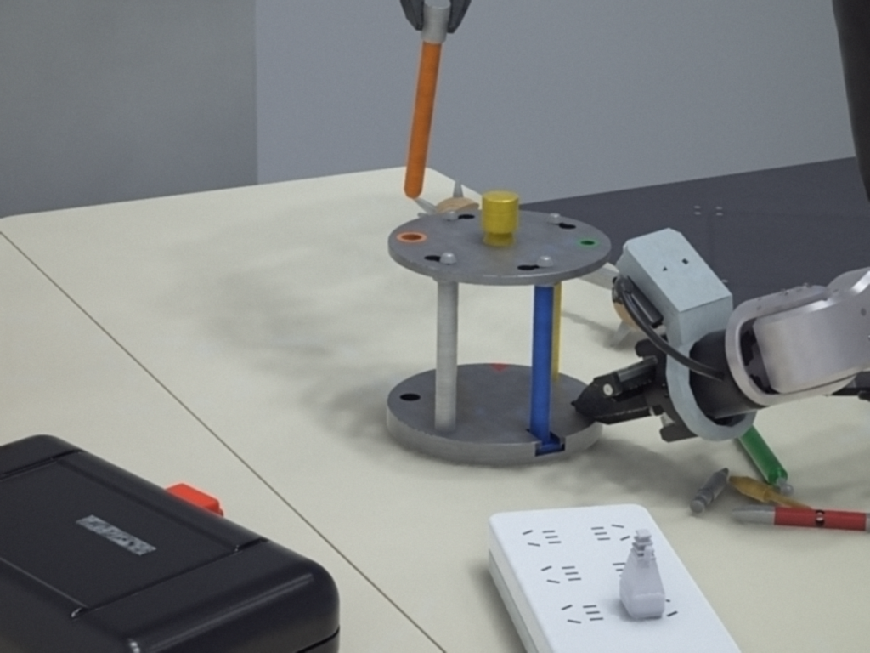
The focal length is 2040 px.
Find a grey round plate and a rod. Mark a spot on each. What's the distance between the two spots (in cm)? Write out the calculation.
Grey round plate: pixel (510, 235), depth ≈ 122.2 cm
Rod: pixel (431, 56), depth ≈ 124.3 cm
Offset in the image plane ≈ 11.9 cm
Depth offset = 124.3 - 122.2 = 2.1 cm
Distance = √(offset in the image plane² + depth offset²) = √(11.9² + 2.1²) = 12.1 cm
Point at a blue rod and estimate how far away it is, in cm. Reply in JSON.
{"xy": [540, 386], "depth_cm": 120.3}
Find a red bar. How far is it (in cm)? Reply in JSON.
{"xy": [759, 516], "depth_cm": 113.5}
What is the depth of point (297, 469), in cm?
120.0
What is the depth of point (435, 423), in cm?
122.1
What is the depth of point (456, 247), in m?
1.214
